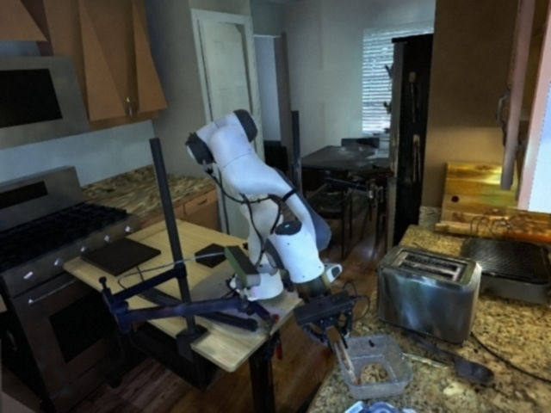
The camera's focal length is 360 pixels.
Does the fridge at <393, 184> appear deeper in the image than the dark serving spoon at <469, 371>? Yes
Does the point at <50, 248> appear deeper in the image than the point at <542, 94>? Yes
Does the cupboard door at <523, 21> appear deeper in the image than the point at <52, 73>? No
Does the point at <121, 272> appear deeper in the image than the silver toaster at <439, 305>? Yes
Does the point at <386, 284> appear deeper in the image than the point at <516, 120>? Yes
Estimate the distance between the camera and the point at <432, 317>. Reply in plain English. In camera coordinates, the point at <432, 317> has a depth of 99 centimeters.
